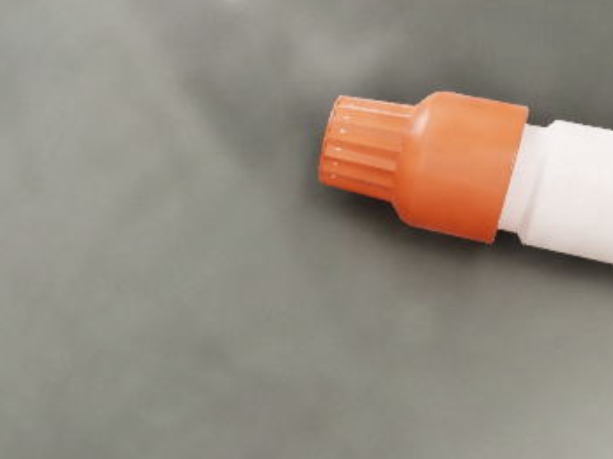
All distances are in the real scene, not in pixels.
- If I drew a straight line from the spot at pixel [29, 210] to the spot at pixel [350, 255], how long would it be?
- My estimate is 0.054m.
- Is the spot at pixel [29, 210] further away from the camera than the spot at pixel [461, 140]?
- yes
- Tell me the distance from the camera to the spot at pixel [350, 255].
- Roughly 0.156m.
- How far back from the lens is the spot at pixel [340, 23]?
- Looks like 0.171m.
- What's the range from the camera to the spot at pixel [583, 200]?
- Looks like 0.138m.
